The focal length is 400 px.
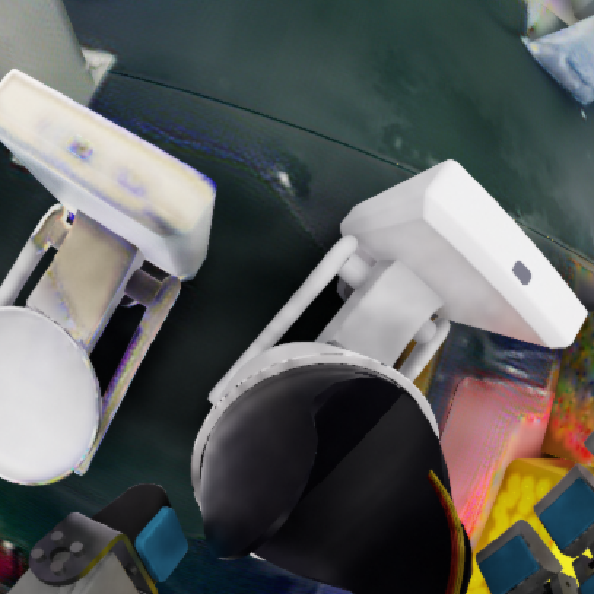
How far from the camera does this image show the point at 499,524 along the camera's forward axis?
27.5cm

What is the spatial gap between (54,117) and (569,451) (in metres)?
0.41

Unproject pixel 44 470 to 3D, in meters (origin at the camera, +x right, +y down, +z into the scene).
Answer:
(-0.136, 0.099, 0.172)

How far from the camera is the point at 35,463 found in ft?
0.57

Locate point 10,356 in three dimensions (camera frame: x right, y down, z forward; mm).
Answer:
(-159, 37, 180)

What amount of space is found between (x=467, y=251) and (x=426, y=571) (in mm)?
122

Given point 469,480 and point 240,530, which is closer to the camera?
point 240,530

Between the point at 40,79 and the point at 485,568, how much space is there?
314mm

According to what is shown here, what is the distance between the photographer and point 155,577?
3.68 inches

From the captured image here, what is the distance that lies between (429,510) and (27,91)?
0.729ft

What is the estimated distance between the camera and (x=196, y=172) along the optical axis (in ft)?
0.39

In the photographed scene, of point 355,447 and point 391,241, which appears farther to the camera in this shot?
point 391,241

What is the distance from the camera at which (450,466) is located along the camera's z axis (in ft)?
0.94

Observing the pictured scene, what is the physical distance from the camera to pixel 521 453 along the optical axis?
0.30m

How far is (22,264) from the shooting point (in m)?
0.19

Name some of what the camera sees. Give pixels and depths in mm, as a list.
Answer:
- round housing (307, 425): 112 mm

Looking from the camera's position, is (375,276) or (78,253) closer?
(78,253)

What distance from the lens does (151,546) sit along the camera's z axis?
93mm
